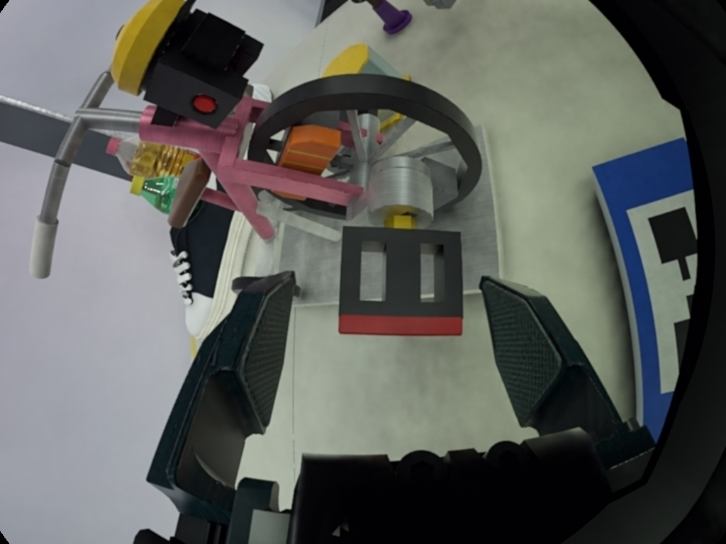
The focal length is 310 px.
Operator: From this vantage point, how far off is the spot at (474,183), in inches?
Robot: Looks like 6.5 in.
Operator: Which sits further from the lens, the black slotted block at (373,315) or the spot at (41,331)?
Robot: My answer is the spot at (41,331).
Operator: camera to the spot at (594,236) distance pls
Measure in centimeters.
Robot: Approximately 14.6 cm.
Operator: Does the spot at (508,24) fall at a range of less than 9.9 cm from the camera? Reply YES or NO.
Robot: NO.
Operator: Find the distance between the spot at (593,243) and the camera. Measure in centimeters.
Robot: Approximately 14.6 cm.
